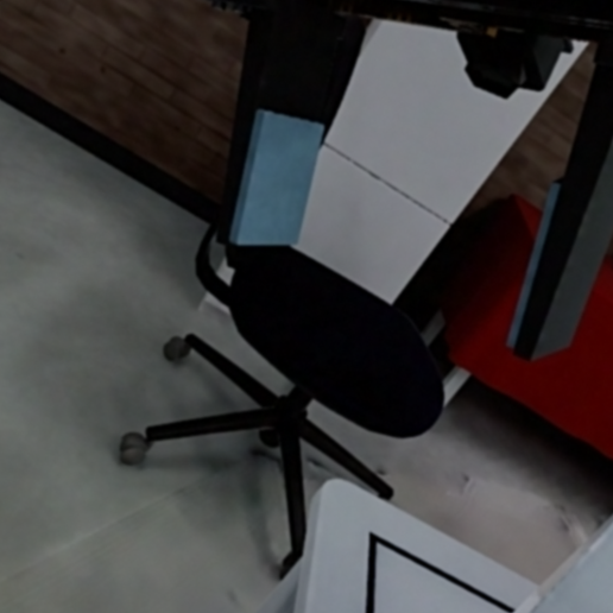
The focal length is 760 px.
Question: Please tell me the depth of the swivel chair at (305, 297) as seen from the camera. Tell me briefly.
Answer: Roughly 1.633 m from the viewpoint.

Question: Is pixel (610, 12) more in the foreground than pixel (64, 471)? Reply YES or NO.
Answer: YES.

Question: How far into the scene is pixel (292, 157), counting from the camera? Tell me briefly.
Answer: Depth: 0.222 m.

